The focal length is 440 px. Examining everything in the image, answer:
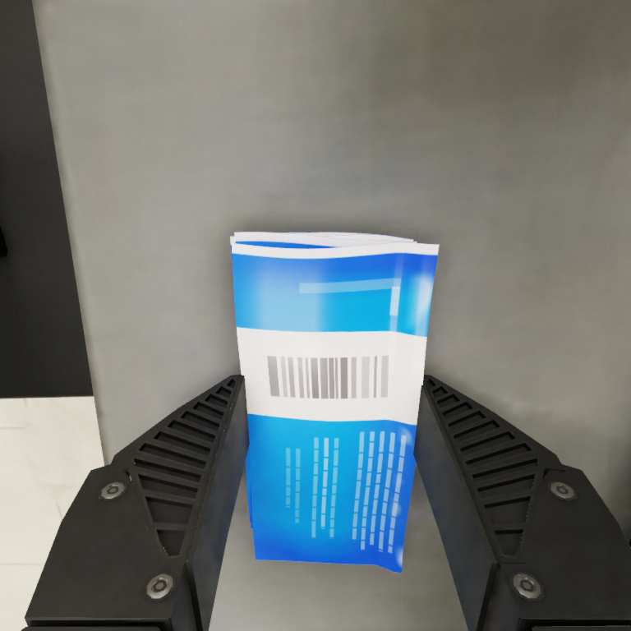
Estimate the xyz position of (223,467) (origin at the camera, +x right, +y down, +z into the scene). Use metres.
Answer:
(-0.023, 0.038, 0.110)

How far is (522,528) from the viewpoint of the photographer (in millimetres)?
87

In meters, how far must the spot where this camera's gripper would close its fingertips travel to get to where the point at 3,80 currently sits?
0.549

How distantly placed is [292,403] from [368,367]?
0.089 feet

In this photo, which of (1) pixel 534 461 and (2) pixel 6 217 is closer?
(1) pixel 534 461

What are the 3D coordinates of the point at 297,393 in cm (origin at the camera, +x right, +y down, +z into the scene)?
(-0.6, 2.5, 13.9)

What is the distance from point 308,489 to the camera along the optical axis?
0.155 meters

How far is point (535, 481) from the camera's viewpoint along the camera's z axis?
0.099m

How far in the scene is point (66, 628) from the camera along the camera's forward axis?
70mm

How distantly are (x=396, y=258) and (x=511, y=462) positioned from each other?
0.192ft

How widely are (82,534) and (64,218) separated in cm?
53.9

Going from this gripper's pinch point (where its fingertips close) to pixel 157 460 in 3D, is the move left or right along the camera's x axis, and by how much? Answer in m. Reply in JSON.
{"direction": "left", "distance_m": 0.042}

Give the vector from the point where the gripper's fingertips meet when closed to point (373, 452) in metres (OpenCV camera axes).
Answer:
(0.015, 0.017, 0.000)

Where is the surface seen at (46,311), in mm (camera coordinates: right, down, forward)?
(-356, -5, 581)

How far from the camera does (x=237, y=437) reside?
0.421ft

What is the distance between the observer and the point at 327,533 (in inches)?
6.44

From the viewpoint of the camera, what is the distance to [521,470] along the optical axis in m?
0.102

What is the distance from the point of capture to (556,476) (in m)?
0.100

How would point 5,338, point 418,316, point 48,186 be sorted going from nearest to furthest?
point 418,316 < point 48,186 < point 5,338

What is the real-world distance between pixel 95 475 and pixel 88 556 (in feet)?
0.073

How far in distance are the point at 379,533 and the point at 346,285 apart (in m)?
0.099

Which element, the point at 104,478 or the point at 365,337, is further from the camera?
the point at 365,337

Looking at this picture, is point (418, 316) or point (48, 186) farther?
point (48, 186)

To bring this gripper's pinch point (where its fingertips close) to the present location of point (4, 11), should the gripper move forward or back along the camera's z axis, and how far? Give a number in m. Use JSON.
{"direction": "forward", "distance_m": 0.300}

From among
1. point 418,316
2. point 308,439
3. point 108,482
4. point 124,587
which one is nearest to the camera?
point 124,587

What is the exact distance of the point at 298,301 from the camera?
0.415ft

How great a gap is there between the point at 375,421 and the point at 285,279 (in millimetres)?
56
